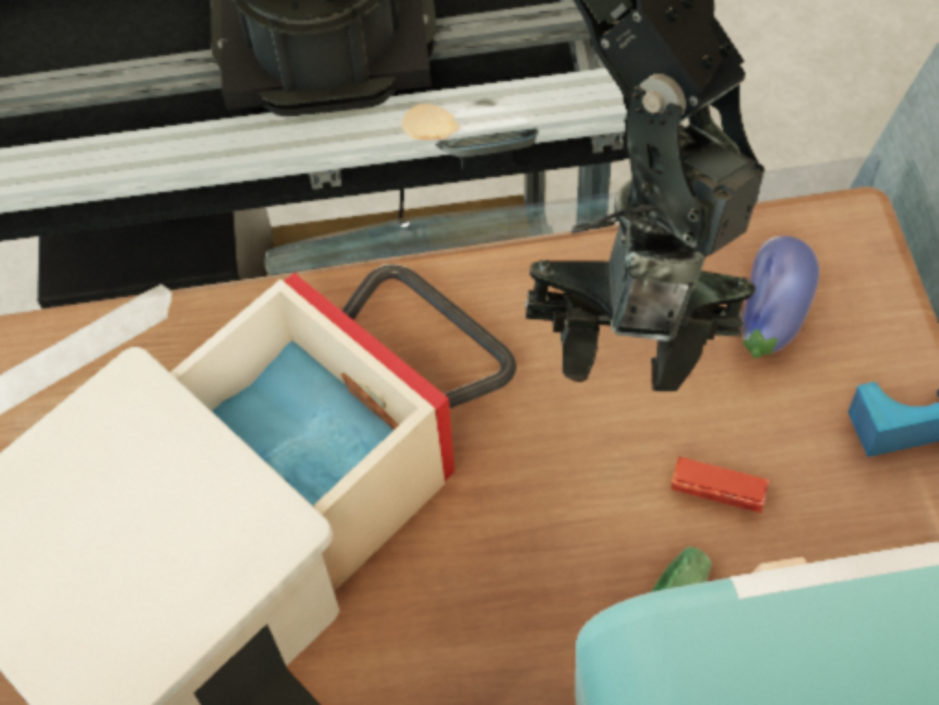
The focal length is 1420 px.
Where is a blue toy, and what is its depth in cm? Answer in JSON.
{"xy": [917, 425], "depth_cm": 72.9}
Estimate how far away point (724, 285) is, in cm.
64.3
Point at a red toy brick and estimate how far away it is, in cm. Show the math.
Pixel: (701, 484)
Opposite edges: (673, 472), (765, 496)
Apparent size = √((765 − 673)² + (496 − 472)²) = 95 px
Real size ≈ 4.8 cm
Depth = focal length × real size / apparent size = 1420 × 4.8 / 95 = 71.7 cm
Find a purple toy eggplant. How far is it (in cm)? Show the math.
Pixel: (773, 325)
Opposite edges: (769, 354), (793, 236)
Apparent size = √((793 − 769)² + (354 − 236)²) = 120 px
Real size ≈ 7.0 cm
Depth = focal length × real size / apparent size = 1420 × 7.0 / 120 = 82.8 cm
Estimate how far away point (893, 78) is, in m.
1.735
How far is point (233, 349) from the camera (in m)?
0.747
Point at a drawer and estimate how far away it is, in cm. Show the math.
Pixel: (382, 375)
Opposite edges: (269, 289), (438, 490)
Apparent size = √((438 − 269)² + (490 − 289)²) = 263 px
Real size ≈ 14.0 cm
Depth = focal length × real size / apparent size = 1420 × 14.0 / 263 = 75.6 cm
